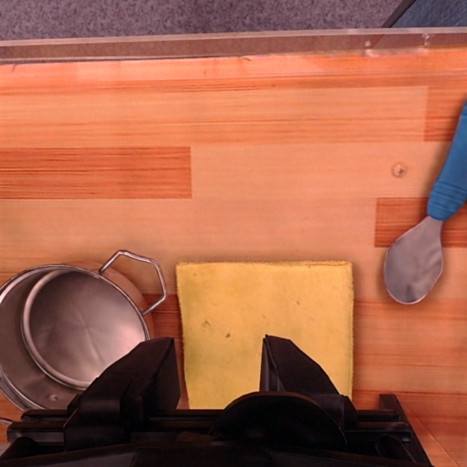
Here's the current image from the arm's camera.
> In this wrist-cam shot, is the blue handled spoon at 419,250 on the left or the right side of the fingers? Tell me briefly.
For the blue handled spoon, it's right.
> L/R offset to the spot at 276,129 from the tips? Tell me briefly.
Looks like 0.030 meters right.
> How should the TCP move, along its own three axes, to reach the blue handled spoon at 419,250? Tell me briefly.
Move 0.115 meters right, 0.034 meters up and 0.086 meters forward.
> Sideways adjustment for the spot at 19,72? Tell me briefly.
Best guess: 0.122 meters left.
